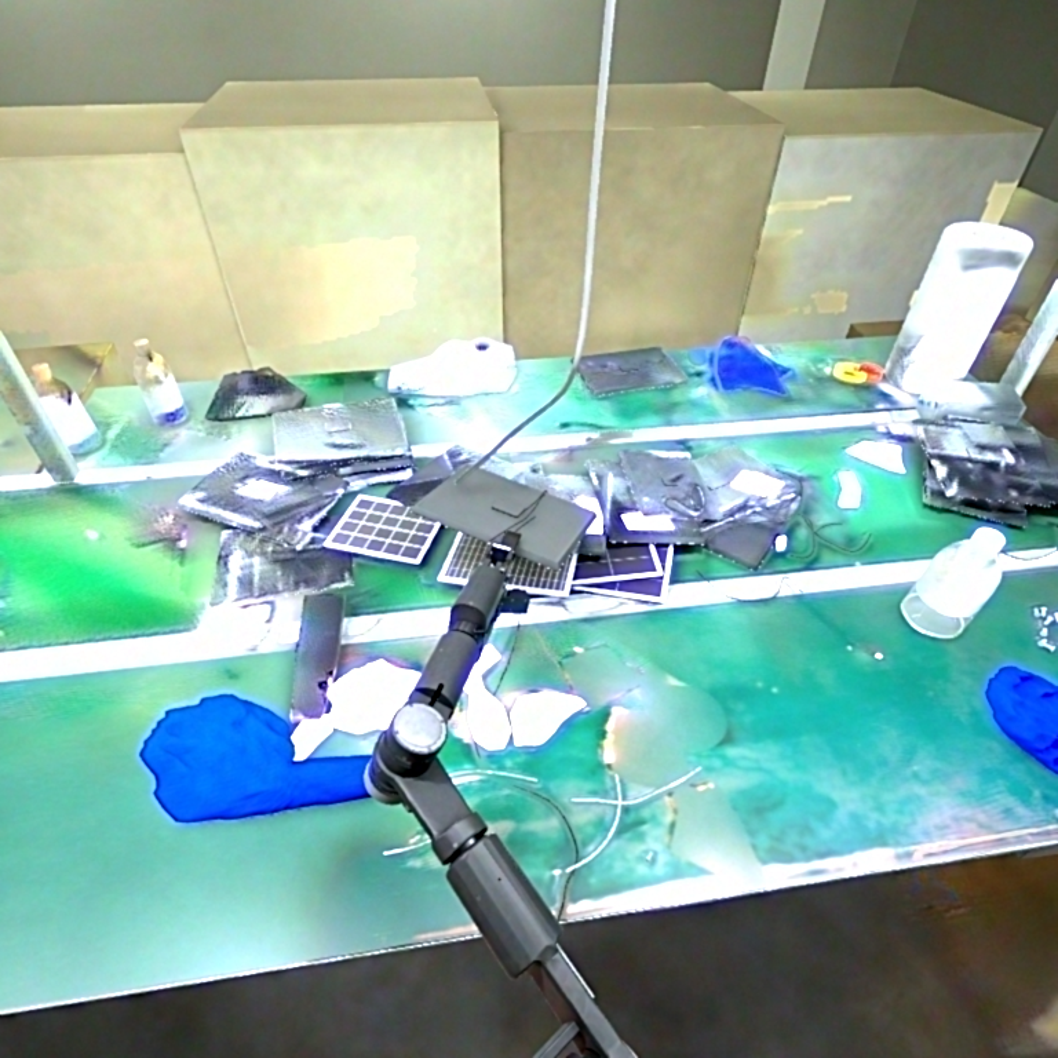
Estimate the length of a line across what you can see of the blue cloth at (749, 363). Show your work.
Physical size: about 16.6 cm
Edges: (717, 361), (786, 366)
Apparent size = sqrt((786 - 717)^2 + (366 - 361)^2) = 69 px
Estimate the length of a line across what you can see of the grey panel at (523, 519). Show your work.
Physical size: about 23.1 cm
Edges: (439, 485), (579, 542)
Apparent size = sqrt((579 - 439)^2 + (542 - 485)^2) = 151 px
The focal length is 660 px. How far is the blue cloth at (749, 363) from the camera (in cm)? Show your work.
Distance = focal length * physical size / apparent size = 660 * 16.6 / 69 = 158.8 cm
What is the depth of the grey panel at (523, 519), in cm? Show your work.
Distance = focal length * physical size / apparent size = 660 * 23.1 / 151 = 101.0 cm
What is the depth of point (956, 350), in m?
1.400
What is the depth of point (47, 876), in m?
0.732
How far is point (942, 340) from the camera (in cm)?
139.5
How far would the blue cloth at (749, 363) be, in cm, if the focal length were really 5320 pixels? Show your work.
Distance = focal length * physical size / apparent size = 5320 * 16.6 / 69 = 1279.9 cm
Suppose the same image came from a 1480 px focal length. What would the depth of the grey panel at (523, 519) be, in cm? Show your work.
Distance = focal length * physical size / apparent size = 1480 * 23.1 / 151 = 226.4 cm
